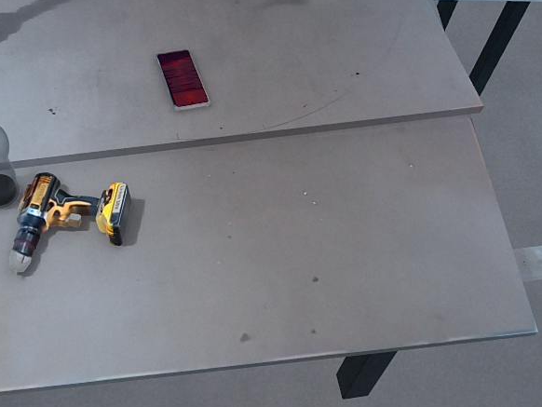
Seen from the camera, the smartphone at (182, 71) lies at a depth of 6.3 feet.
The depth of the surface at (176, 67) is 6.3 feet.
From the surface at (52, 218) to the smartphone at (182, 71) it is 1.6 feet.
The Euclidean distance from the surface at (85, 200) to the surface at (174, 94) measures 1.2 feet.
